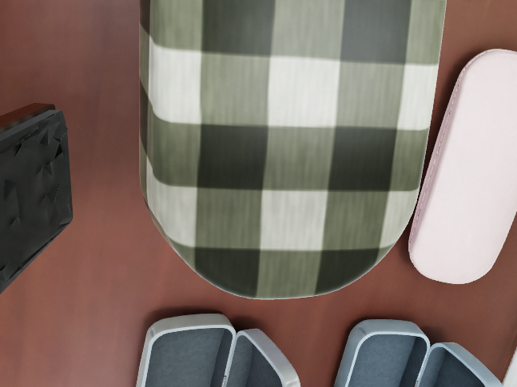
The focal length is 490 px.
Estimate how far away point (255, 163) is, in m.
0.095
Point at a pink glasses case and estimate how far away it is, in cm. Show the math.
Position in the image: (483, 171)
Edge pixels: (443, 282), (516, 52)
Apparent size = √((516 − 443)² + (282 − 52)²) = 241 px
Actual size ≈ 15.9 cm
Depth = focal length × actual size ÷ apparent size = 490 × 15.9 ÷ 241 = 32.3 cm
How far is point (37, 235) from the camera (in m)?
0.081
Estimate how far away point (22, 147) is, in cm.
7.4
